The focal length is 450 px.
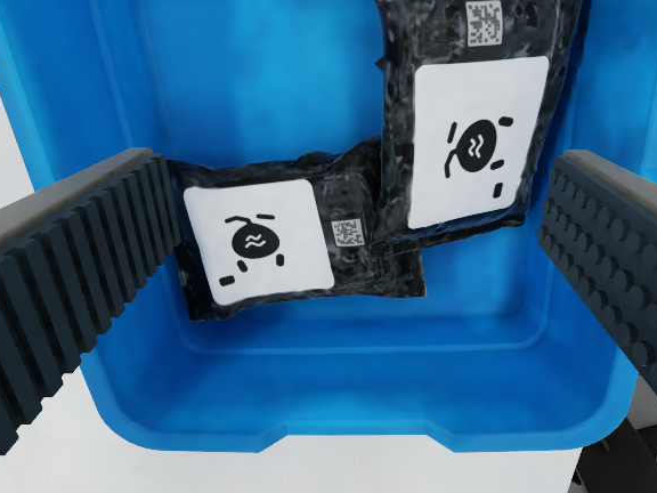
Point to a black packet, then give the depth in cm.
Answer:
(436,129), 17.1 cm

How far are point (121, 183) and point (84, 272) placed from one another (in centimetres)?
1.6

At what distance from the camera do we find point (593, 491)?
0.70 metres

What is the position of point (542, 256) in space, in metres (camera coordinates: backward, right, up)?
(-0.220, 0.108, -0.005)

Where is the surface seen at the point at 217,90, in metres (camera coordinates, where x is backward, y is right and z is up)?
(-0.224, -0.055, 0.077)

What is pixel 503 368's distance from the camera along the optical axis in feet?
0.74

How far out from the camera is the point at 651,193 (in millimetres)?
61

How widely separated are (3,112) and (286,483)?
0.30 metres

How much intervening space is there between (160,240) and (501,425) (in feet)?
0.58

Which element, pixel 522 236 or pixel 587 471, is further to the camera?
pixel 587 471

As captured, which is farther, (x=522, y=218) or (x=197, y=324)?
(x=197, y=324)

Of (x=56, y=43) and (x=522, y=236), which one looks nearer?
(x=56, y=43)

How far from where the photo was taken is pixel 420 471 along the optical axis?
0.32 metres

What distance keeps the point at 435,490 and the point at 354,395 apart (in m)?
0.16

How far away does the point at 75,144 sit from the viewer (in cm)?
18.6

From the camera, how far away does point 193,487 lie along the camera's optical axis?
1.137 feet

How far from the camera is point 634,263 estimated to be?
0.06 m

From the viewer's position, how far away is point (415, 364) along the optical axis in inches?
9.20
